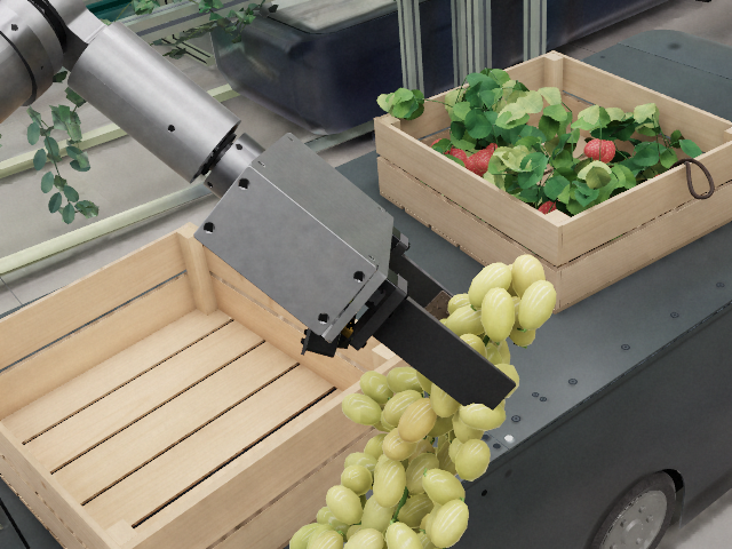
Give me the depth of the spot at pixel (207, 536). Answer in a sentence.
The spot at pixel (207, 536) appears at a camera distance of 0.95m.
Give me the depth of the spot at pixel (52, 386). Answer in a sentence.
The spot at pixel (52, 386) appears at a camera distance of 1.28m.
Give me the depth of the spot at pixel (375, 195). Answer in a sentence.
The spot at pixel (375, 195) appears at a camera distance of 1.64m.
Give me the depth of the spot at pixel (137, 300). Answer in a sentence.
The spot at pixel (137, 300) appears at a camera distance of 1.33m.
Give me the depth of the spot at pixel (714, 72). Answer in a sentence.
The spot at pixel (714, 72) appears at a camera distance of 1.92m.
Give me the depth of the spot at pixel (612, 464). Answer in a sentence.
The spot at pixel (612, 464) appears at a camera distance of 1.31m.
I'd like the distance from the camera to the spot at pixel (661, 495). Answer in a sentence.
Relative to the camera, the spot at pixel (661, 495) sits at a depth of 1.45m.
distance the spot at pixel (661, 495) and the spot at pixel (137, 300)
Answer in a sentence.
Measured in 3D, the distance from the spot at pixel (661, 495) to the spot at pixel (137, 300) is 0.82m.
